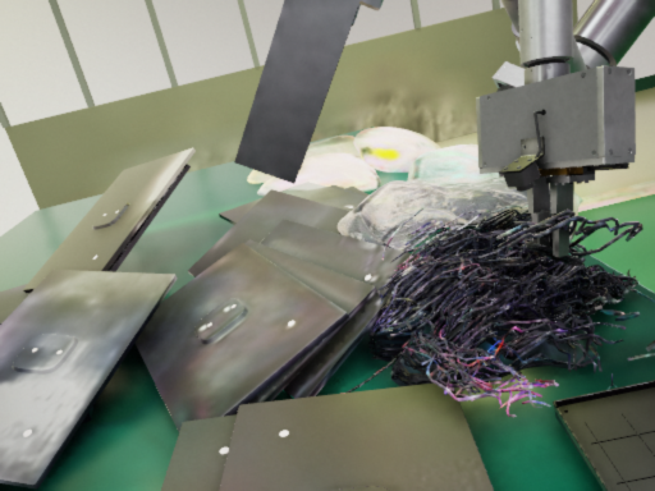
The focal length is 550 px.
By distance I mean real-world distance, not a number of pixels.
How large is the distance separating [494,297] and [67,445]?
57.2 cm

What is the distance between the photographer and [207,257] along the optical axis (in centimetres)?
111.5

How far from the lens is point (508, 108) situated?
21.86 inches

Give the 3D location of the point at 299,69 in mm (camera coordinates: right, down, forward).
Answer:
(-6, -39, 123)

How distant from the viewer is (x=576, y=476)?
0.489 metres

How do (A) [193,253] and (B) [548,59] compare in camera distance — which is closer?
(B) [548,59]

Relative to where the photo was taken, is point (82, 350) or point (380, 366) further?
point (82, 350)

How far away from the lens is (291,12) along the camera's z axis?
118 mm

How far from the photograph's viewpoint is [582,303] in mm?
678

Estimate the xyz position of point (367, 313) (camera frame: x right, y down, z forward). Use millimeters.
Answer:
(52, 89, 712)

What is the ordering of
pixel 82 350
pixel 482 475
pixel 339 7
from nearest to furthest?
pixel 339 7, pixel 482 475, pixel 82 350

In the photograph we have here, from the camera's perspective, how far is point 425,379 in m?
0.634

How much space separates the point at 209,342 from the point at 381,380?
0.856ft

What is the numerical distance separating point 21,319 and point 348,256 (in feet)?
1.758

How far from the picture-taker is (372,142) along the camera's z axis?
1750 mm

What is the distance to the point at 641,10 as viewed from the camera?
2.446ft

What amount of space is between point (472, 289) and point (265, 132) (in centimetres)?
57.0
